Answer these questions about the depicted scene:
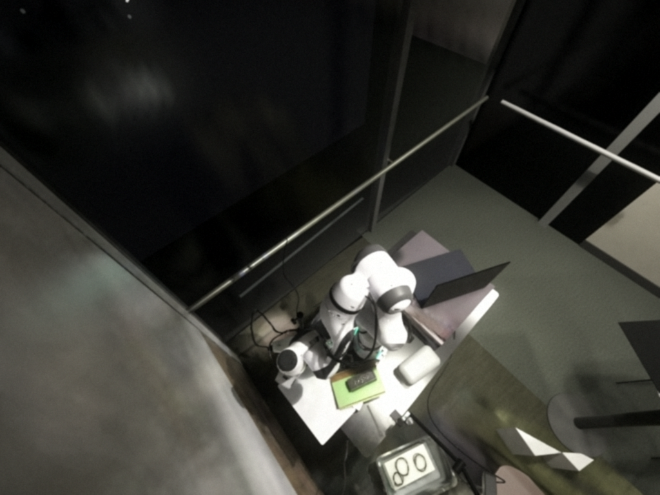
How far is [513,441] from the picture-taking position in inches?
74.08

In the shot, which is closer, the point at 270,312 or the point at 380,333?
the point at 380,333

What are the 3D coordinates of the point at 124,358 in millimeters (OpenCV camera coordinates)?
(-392, 212, 575)

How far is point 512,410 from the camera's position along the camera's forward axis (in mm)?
2086

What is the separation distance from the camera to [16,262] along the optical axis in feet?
1.484

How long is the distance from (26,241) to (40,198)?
0.259m

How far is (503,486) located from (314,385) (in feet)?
2.911

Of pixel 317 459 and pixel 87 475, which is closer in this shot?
pixel 87 475

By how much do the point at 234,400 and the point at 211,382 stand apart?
229mm

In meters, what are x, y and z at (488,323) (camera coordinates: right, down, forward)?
(1.276, 0.613, 2.419)

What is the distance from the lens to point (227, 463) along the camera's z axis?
0.716 metres

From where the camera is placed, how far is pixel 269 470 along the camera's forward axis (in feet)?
3.354

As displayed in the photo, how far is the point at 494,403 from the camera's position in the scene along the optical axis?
211.3 centimetres

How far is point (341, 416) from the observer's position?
1286 millimetres

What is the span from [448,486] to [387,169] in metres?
1.950

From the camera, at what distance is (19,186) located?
2.095 ft

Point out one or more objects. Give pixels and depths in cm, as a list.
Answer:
- white case (406,368): 134.1 cm
- laptop (436,274): 154.5 cm
- white rectangular slab (403,468): 180.5 cm
- dark grey duster (359,379): 131.4 cm
- folded sheet (514,437): 184.9 cm

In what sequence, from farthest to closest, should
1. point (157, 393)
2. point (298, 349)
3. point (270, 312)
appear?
point (270, 312), point (298, 349), point (157, 393)
